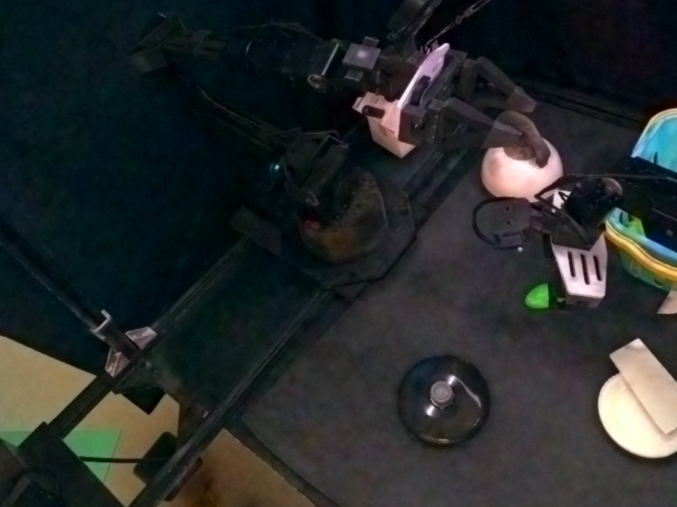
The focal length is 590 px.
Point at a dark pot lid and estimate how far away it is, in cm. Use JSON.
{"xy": [433, 412], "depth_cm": 70.5}
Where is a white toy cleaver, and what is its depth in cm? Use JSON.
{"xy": [642, 375], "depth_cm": 69.9}
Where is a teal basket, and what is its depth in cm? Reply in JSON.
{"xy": [675, 130], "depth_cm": 82.8}
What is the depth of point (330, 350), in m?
0.796
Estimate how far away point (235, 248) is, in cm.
92.3
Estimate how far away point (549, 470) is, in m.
0.660
